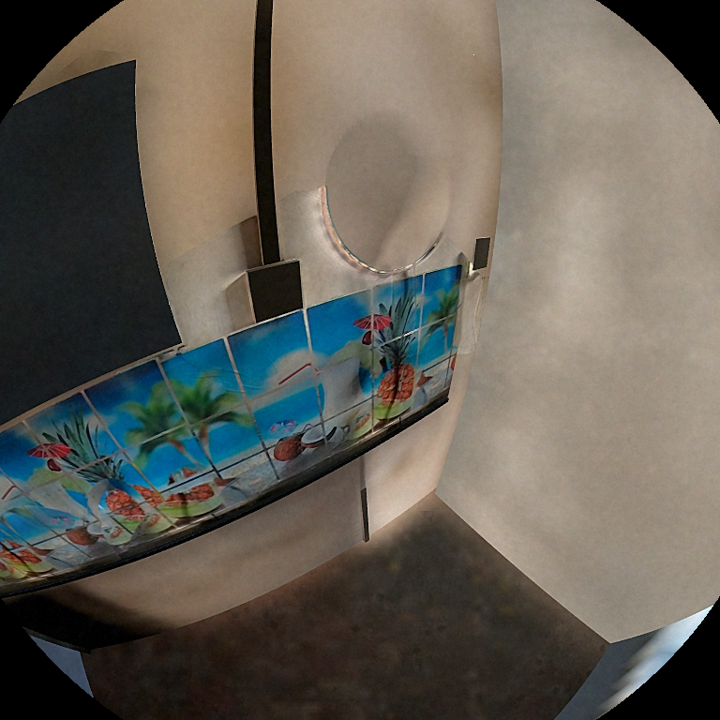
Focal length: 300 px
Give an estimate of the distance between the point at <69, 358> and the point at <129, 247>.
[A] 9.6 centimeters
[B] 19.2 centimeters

B

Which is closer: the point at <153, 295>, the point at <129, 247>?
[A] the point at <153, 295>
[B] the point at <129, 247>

B

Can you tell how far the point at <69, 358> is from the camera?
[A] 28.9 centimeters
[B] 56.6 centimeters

A

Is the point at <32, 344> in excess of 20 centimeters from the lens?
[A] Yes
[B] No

A

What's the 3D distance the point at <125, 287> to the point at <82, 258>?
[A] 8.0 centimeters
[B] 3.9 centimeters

A

